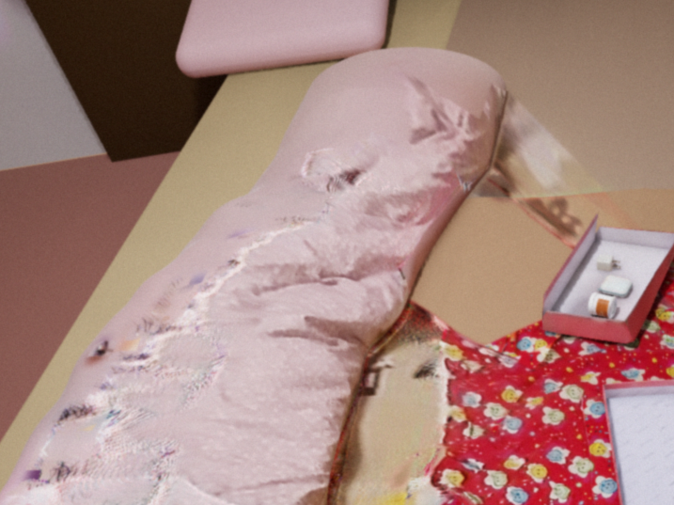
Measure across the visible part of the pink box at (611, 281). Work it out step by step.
Real size ≈ 18.3 cm
Edges: (565, 261), (654, 300)
Size in the image = √((654 - 565)² + (300 - 261)²) = 97 px
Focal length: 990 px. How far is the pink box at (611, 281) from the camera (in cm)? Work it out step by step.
Distance from the camera = focal length · real size / size in the image = 990 · 18.3 / 97 = 186.8 cm
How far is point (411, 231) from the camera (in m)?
2.121
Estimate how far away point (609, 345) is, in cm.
184.8
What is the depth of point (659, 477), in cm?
160.2
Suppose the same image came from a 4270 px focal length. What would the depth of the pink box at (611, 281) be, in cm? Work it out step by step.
Distance from the camera = focal length · real size / size in the image = 4270 · 18.3 / 97 = 805.6 cm
